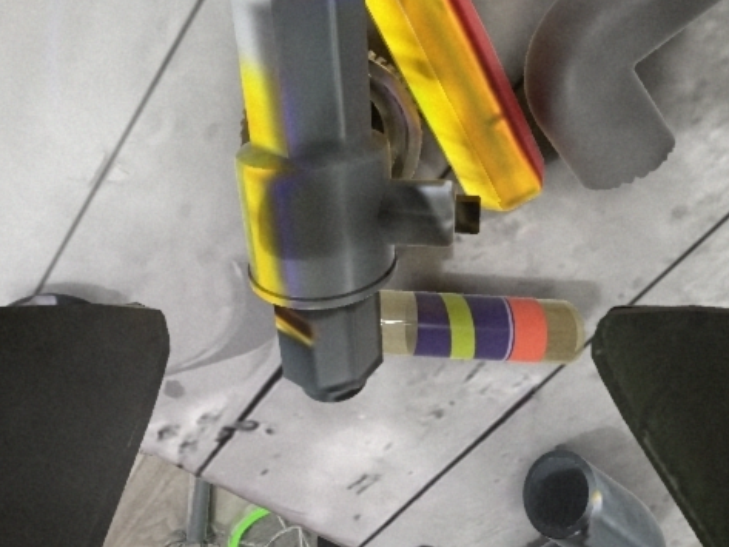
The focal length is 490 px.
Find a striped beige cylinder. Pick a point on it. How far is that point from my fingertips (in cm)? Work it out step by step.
Where the fingertips would meet: at (378, 300), depth ≈ 9.2 cm
Striped beige cylinder: at (447, 313), depth ≈ 16.9 cm
Ahead = object depth − fingertip depth = 16.9 − 9.2 = 7.7 cm
Right of the fingertips ≈ 3.3 cm
Down from the fingertips ≈ 2.0 cm
Total distance = √(ahead² + right² + down²) = √(7.7² + 3.3² + 2.0²) = 8.6 cm
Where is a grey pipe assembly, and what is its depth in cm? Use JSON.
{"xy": [304, 261], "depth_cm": 11.6}
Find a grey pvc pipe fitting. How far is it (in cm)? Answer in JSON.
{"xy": [611, 128], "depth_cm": 13.3}
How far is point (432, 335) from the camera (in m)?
0.167
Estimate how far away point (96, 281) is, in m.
0.187
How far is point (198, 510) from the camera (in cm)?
65.8
